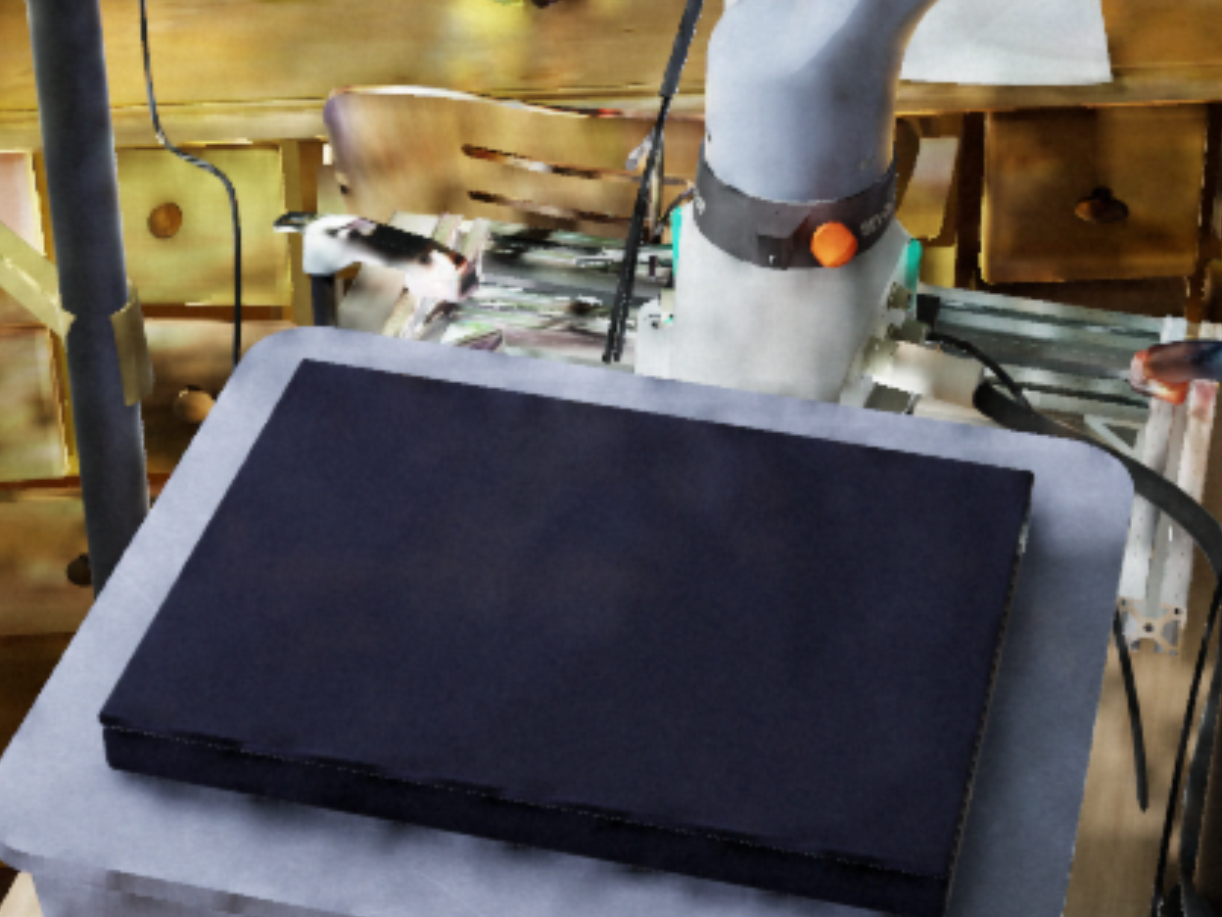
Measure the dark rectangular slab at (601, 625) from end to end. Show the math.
Physical span: about 36.1 cm
Opposite edges: (191, 550), (992, 698)
Apparent span = sqrt((992 - 191)^2 + (698 - 550)^2) = 815 px
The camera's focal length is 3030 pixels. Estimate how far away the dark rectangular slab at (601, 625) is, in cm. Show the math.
Distance from the camera = focal length * physical span / apparent span = 3030 * 36.1 / 815 = 134.2 cm
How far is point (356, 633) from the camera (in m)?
1.311
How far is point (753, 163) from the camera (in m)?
1.728
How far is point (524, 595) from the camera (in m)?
1.333
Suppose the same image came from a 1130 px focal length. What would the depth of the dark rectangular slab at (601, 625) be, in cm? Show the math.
Distance from the camera = focal length * physical span / apparent span = 1130 * 36.1 / 815 = 50.1 cm
